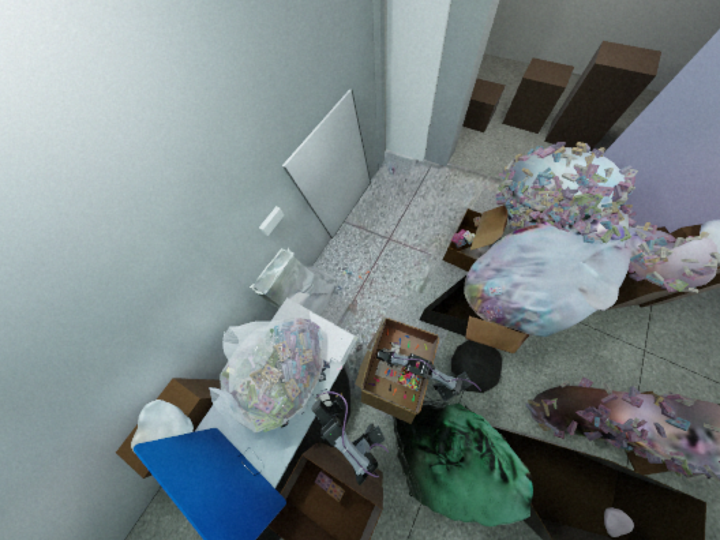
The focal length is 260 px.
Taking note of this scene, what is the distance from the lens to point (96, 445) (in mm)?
1430

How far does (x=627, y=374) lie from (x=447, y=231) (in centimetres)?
191.7

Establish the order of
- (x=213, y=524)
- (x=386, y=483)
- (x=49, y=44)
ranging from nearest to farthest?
1. (x=49, y=44)
2. (x=213, y=524)
3. (x=386, y=483)

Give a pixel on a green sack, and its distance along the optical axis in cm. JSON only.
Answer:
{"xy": [468, 486], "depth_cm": 147.3}

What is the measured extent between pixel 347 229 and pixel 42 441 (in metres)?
2.43

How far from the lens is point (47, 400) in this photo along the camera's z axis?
1.13m

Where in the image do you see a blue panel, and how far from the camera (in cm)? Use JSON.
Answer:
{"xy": [209, 461], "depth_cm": 131.1}

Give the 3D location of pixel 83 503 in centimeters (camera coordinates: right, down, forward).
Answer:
(-154.1, 130.9, 152.6)

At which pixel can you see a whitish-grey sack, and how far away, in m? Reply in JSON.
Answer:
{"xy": [280, 284], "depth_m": 1.884}

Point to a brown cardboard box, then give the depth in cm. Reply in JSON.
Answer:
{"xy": [412, 408], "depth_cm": 171.6}

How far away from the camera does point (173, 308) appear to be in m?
1.48

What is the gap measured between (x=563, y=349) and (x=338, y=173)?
8.187ft

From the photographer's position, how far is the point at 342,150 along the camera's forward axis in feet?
7.39

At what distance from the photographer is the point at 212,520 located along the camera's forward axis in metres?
1.03

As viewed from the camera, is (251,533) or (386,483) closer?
(251,533)

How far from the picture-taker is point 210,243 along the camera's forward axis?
1508 mm

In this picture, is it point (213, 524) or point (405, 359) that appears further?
point (405, 359)

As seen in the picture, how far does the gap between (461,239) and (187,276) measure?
2.16 metres

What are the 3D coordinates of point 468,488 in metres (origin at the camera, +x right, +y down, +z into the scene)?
(0.620, 1.233, 1.467)

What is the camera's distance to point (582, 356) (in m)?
2.17

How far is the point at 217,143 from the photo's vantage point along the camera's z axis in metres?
1.29
